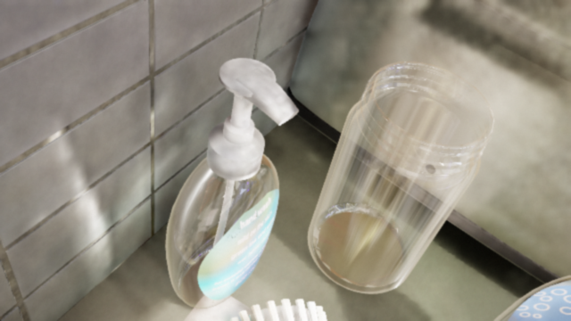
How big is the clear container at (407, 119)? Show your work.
True span: about 15.7 cm
Edges: (329, 278), (455, 74)
Apparent span = sqrt((455 - 329)^2 + (278 - 74)^2) = 240 px
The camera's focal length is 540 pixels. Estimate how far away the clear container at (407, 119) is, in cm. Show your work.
Distance = focal length * true span / apparent span = 540 * 15.7 / 240 = 35.3 cm
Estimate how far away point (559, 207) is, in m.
0.338
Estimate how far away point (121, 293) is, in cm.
34.8
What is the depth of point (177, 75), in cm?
29.7
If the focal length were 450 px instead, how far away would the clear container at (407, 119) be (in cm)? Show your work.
Distance = focal length * true span / apparent span = 450 * 15.7 / 240 = 29.4 cm
